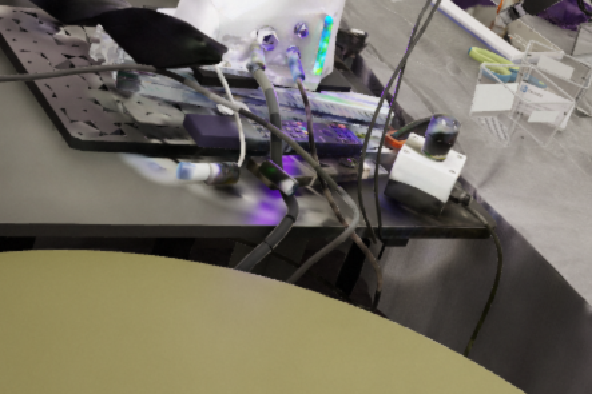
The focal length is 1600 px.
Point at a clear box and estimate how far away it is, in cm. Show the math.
Location: (512, 95)
Endpoints: (477, 82), (557, 130)
Size in the image = √((557 − 477)² + (130 − 82)²) = 93 px
Real size ≈ 12.4 cm
Distance from the camera = focal length × real size / size in the image = 1600 × 12.4 / 93 = 213.3 cm
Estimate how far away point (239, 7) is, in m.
1.816
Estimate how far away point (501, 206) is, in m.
1.944
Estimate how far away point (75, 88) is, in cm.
176.5
